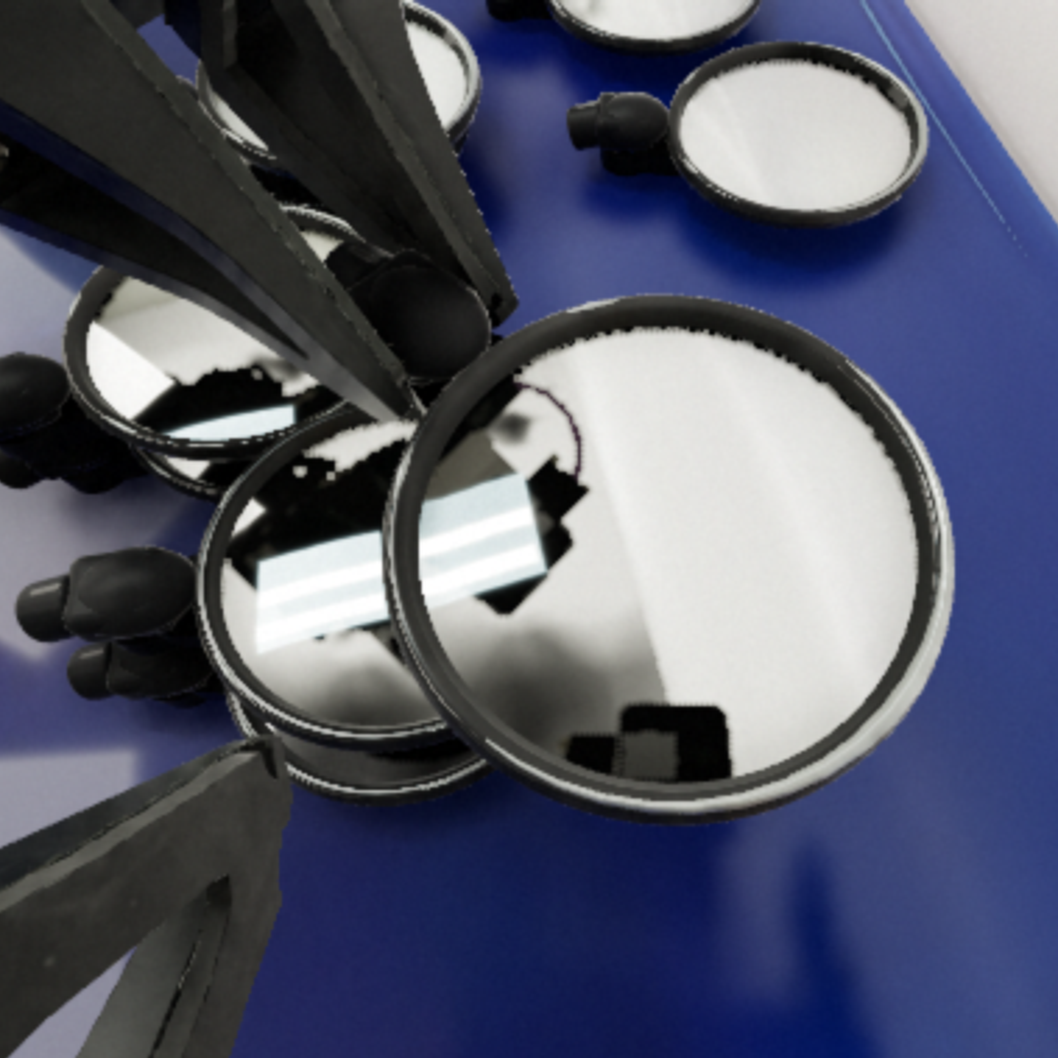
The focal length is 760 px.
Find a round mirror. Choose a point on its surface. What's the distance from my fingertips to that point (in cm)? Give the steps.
Where the fingertips would meet: at (694, 784), depth ≈ 8.3 cm
Round mirror: at (702, 646), depth ≈ 10.0 cm
Forward = object depth − fingertip depth = 10.0 − 8.3 = 1.7 cm
Right of the fingertips ≈ 0.2 cm
Down from the fingertips ≈ -1.3 cm
Distance = √(forward² + right² + down²) = √(1.7² + 0.2² + (-1.3)²) = 2.1 cm
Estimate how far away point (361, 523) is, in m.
0.162
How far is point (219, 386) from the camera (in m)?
0.176
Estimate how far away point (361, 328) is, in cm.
10.8
